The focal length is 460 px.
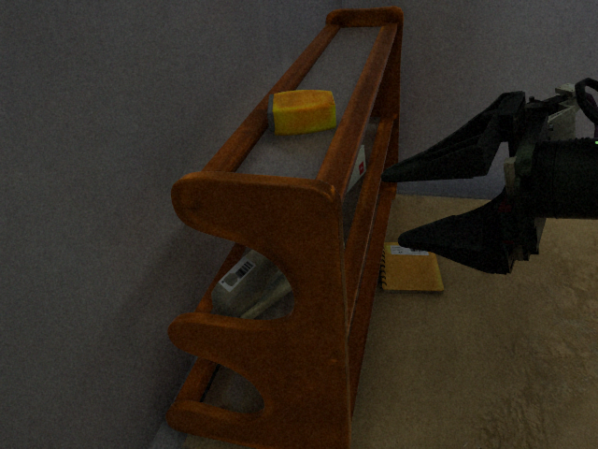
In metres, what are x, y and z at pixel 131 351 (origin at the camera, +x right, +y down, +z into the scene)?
(-0.155, 0.117, 0.422)

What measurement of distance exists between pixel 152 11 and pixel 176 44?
0.152 feet

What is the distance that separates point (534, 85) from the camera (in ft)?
2.299

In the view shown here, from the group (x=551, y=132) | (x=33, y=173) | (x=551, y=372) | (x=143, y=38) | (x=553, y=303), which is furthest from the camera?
(x=553, y=303)

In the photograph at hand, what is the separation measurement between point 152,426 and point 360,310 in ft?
0.880

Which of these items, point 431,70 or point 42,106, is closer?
point 42,106

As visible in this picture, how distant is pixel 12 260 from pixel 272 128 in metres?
0.204

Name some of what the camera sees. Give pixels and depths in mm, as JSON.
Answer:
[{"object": "small yellow box", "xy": [321, 108], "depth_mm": 361}, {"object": "wooden rack", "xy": [272, 377], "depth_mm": 378}]

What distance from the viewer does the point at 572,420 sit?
0.456 meters

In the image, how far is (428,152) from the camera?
0.350 meters

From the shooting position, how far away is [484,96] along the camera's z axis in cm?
72.8

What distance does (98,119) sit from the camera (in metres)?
0.358

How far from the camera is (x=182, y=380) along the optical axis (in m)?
0.528

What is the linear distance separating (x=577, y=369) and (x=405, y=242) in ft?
0.964

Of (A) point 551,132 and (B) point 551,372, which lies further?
(B) point 551,372

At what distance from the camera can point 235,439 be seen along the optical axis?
455mm

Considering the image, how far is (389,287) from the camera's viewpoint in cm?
61.7

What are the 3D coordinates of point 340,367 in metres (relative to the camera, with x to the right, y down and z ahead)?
(0.032, 0.108, 0.347)
